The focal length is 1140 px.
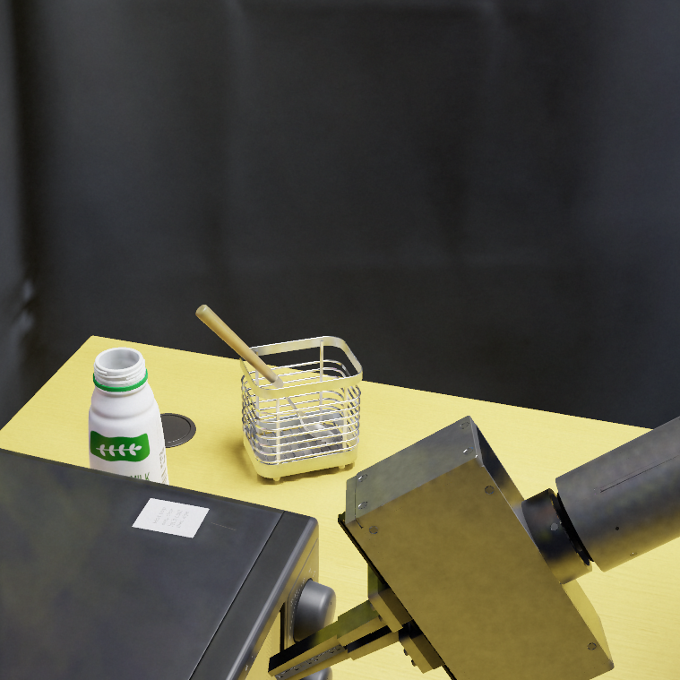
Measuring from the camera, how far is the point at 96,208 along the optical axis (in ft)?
5.15

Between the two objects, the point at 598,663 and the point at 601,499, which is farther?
the point at 598,663

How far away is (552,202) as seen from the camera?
154.1cm

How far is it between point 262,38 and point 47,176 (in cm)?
34.7

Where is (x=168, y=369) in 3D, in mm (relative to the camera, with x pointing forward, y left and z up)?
(1197, 180, -31)

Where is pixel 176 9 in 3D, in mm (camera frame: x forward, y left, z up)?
(1416, 203, 411)

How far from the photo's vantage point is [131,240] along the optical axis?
5.252 ft

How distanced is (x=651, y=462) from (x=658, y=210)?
3.532 ft

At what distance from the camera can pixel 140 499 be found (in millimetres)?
692

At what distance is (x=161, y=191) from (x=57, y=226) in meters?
0.16

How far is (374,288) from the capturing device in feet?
5.32

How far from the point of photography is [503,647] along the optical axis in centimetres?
57.9

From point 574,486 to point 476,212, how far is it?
1030 millimetres

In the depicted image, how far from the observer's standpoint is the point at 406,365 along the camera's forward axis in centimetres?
168.6

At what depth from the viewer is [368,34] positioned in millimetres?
1436

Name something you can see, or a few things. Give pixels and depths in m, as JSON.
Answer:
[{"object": "wooden-handled spoon", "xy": [262, 369], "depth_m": 1.023}, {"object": "silver wire basket", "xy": [304, 447], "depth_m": 1.065}, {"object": "white drink bottle", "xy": [141, 438], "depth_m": 0.843}]

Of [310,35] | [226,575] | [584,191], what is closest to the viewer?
[226,575]

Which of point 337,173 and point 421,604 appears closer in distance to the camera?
point 421,604
